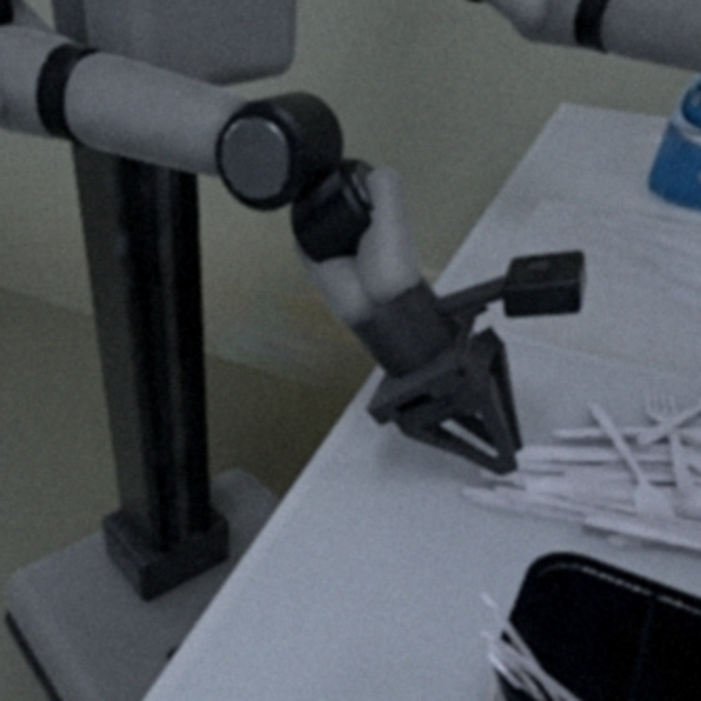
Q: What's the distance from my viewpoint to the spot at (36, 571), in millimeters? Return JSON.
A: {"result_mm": 1108}
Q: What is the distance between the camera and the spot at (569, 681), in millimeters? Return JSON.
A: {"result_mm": 368}
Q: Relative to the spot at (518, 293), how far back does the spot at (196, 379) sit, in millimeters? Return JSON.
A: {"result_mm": 495}
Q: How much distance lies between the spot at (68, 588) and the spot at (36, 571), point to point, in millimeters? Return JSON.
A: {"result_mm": 64}
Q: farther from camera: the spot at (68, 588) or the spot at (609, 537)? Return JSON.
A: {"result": "spot at (68, 588)"}
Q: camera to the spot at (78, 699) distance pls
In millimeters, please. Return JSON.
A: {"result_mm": 951}
